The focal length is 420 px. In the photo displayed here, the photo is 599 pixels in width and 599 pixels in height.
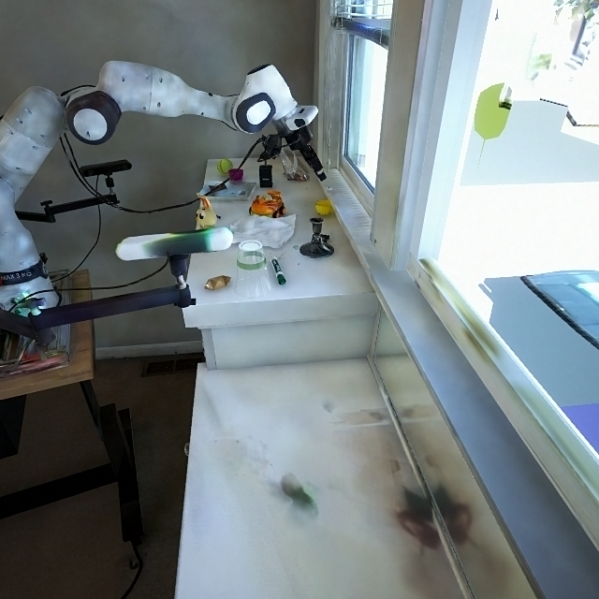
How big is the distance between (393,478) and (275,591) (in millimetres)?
295

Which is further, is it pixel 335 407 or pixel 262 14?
pixel 262 14

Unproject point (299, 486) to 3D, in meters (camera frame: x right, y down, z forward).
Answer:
(0.001, 0.358, 0.807)

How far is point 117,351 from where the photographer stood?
2350 mm

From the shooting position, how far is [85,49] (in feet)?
5.31

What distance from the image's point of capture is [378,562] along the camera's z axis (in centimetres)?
69.4

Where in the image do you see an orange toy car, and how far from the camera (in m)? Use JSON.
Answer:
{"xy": [276, 207], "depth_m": 1.318}

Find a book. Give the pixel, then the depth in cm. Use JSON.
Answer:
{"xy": [241, 192], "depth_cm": 148.9}

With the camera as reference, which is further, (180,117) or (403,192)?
(180,117)

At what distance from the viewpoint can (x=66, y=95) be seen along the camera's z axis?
1.00 metres

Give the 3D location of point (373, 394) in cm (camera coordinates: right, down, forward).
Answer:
(17.8, 22.7, 100.8)

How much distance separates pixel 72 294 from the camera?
1.39 m

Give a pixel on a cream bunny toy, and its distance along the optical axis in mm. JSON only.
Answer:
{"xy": [206, 211], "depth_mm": 1144}

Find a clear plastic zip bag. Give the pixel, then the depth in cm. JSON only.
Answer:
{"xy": [289, 158], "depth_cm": 168.0}

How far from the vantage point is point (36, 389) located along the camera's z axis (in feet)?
3.44

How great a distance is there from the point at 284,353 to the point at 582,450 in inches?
27.31

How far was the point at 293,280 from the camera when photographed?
3.358ft

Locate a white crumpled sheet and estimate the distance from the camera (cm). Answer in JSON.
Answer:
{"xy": [269, 228], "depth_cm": 125.7}

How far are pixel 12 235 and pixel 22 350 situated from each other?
0.29 meters

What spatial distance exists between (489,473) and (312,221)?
748 mm

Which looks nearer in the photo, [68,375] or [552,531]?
[552,531]

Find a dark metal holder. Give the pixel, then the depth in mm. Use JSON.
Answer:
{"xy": [308, 251], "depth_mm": 1128}

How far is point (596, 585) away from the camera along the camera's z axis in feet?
1.35
